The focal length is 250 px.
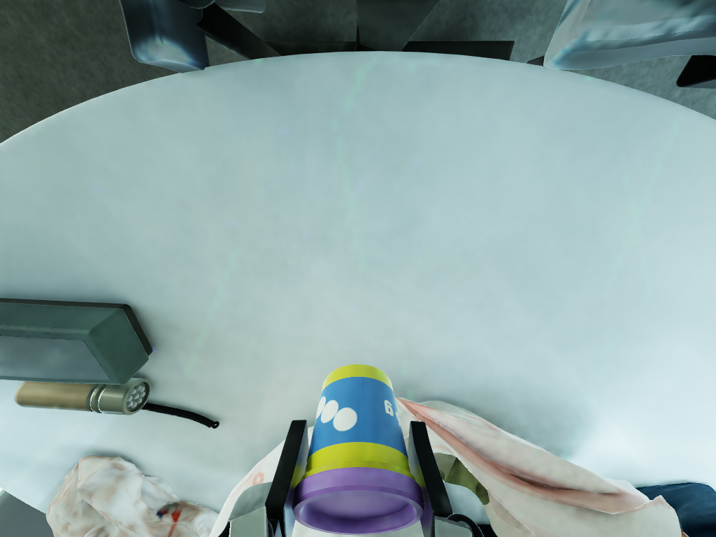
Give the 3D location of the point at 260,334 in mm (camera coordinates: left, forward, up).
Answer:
(72, 187, -49)

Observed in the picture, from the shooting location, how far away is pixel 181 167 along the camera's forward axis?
0.421 feet

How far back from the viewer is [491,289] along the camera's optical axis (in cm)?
16.1

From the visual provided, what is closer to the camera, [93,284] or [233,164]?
[233,164]

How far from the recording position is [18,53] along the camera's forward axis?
68.9 centimetres

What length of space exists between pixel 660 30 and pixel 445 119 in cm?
6.3

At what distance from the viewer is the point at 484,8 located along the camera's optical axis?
2.049ft

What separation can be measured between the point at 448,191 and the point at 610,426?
28.3 centimetres

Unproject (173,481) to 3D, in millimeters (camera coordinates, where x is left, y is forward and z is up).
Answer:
(237, 323, -273)

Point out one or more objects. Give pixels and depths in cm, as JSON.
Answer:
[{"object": "grey rectangular block", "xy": [115, 358], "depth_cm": 16.4}, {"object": "blue yellow container", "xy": [364, 404], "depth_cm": 11.1}]

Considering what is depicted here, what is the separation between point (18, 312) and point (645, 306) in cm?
40.3

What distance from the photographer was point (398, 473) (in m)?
0.090

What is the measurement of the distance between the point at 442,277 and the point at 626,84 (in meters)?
1.014

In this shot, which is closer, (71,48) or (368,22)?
(368,22)

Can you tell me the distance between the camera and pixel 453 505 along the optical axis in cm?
8.7

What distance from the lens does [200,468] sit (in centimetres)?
30.2

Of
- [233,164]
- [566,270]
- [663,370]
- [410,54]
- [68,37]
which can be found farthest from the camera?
[68,37]

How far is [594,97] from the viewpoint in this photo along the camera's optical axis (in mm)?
109
